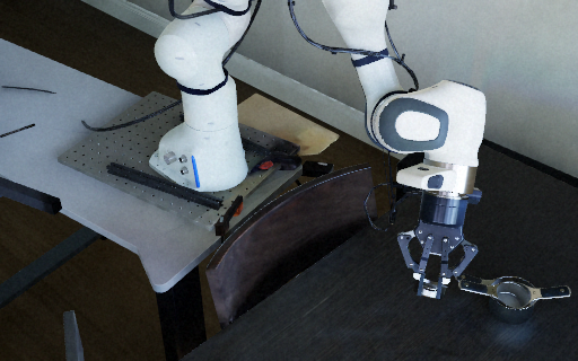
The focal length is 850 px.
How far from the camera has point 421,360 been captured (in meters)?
1.502

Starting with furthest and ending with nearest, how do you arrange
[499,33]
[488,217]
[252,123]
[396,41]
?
[396,41] → [499,33] → [252,123] → [488,217]

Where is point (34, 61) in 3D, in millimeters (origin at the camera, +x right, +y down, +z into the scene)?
(-687, -322, 2302)

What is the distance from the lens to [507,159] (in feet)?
6.499

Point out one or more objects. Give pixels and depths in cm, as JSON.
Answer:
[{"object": "grey bar", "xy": [71, 332], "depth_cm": 155.7}, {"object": "silver measuring cup", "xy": [519, 296], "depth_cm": 159.4}]

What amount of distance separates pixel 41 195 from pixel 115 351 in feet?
4.212

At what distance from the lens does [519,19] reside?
263.5 centimetres

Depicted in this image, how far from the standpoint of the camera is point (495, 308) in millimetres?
1565

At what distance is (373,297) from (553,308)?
1.105ft

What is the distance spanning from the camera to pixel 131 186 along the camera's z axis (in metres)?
1.819

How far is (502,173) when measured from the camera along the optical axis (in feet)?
6.362

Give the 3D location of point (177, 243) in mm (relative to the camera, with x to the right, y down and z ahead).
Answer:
(-221, 124, 1692)

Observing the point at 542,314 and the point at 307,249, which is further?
the point at 307,249

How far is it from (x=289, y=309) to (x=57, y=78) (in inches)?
39.59

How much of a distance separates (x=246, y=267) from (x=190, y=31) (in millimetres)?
461

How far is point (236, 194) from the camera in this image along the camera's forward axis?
1786mm

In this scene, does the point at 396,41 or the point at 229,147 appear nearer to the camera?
the point at 229,147

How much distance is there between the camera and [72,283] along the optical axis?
277.6cm
